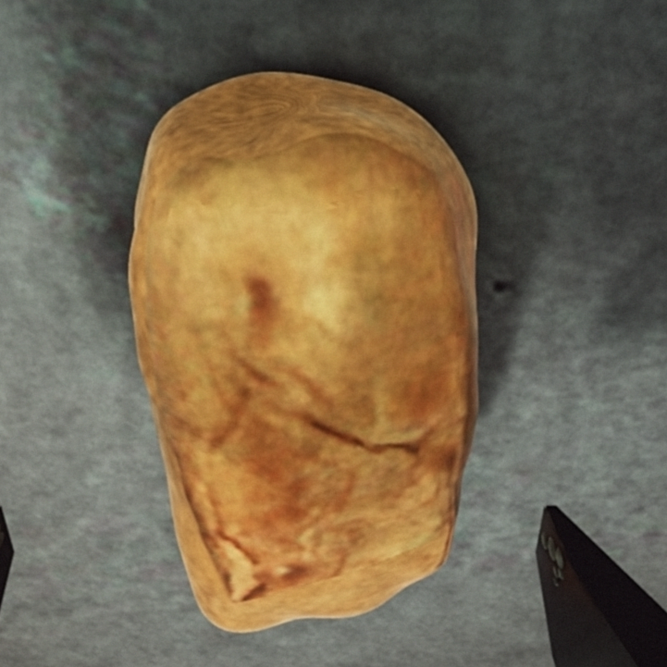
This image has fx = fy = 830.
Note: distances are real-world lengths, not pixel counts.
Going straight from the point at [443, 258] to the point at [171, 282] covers 33 mm.
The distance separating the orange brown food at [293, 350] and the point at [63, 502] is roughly 103 mm.
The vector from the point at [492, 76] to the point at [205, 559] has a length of 86 mm.
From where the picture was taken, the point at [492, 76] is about 130 mm away.
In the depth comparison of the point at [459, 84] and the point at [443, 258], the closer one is the point at [443, 258].
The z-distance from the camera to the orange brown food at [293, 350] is 100 mm.
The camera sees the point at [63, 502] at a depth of 181 mm.
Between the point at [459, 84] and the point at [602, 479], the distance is 90 mm.
